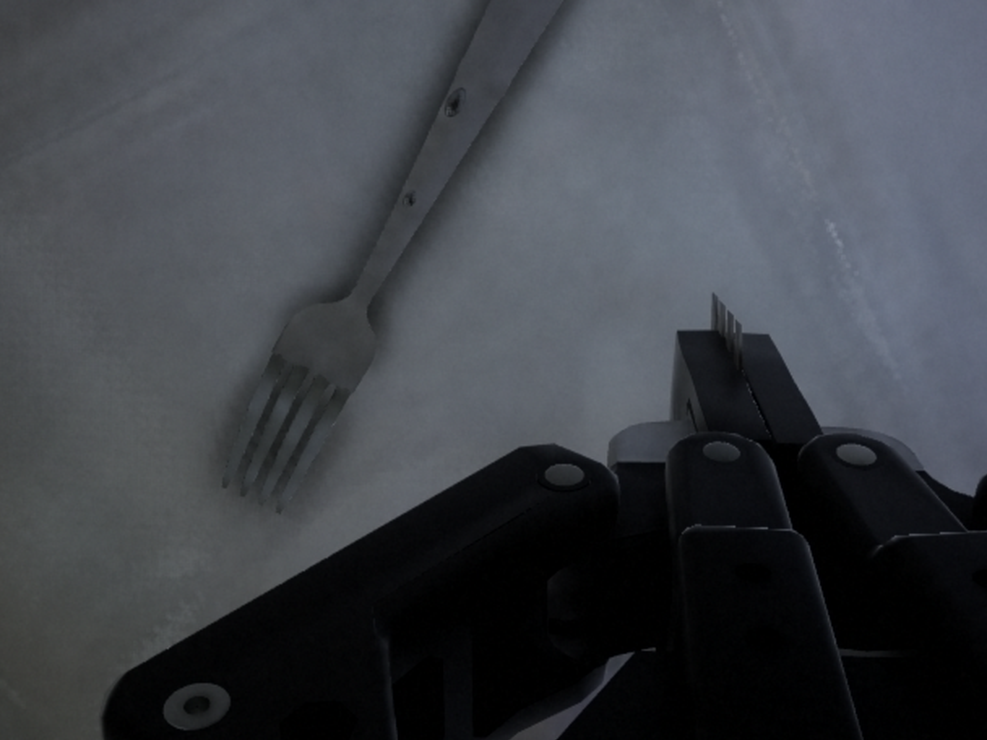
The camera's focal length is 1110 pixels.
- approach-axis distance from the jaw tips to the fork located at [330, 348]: 154 mm
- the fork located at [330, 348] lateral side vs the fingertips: left
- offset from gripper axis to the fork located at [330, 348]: left 87 mm, then down 59 mm
